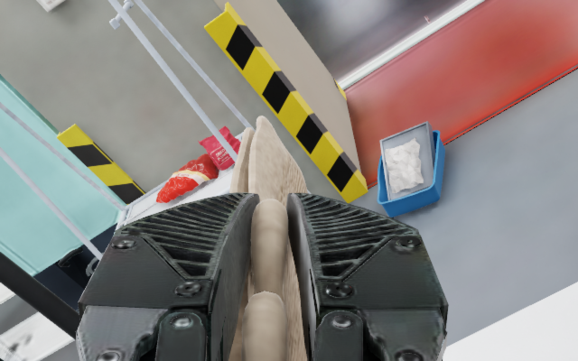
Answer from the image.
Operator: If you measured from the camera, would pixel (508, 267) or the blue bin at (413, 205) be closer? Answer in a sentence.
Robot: It's pixel (508, 267).
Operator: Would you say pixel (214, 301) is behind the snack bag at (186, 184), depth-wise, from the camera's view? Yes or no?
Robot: no
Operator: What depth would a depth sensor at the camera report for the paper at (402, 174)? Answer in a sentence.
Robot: It's 2.15 meters away.
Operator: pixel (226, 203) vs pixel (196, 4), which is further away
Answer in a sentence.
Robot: Pixel (196, 4) is further away.
